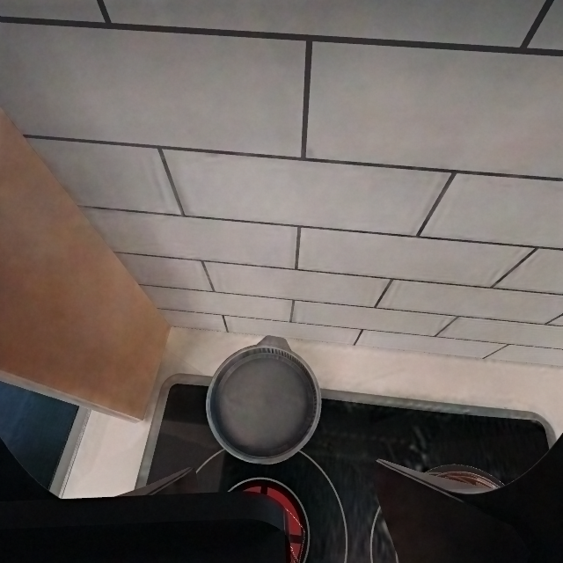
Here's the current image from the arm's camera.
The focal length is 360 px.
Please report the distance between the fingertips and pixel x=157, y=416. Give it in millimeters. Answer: The gap is 137 mm.
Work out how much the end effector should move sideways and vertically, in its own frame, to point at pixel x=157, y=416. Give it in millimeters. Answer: To line the gripper up with pixel x=157, y=416 in its own frame, it should move 86 mm left and 55 mm down.
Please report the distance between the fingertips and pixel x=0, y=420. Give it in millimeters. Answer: The gap is 357 mm.
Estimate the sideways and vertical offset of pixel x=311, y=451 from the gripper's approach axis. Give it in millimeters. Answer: The alignment correction needed for pixel x=311, y=451 in the tool frame is 21 mm right and 69 mm down.
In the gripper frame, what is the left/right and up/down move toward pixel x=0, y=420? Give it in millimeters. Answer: Move the gripper 277 mm left and 136 mm down.
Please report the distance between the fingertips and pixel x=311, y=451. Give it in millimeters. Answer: The gap is 102 mm.
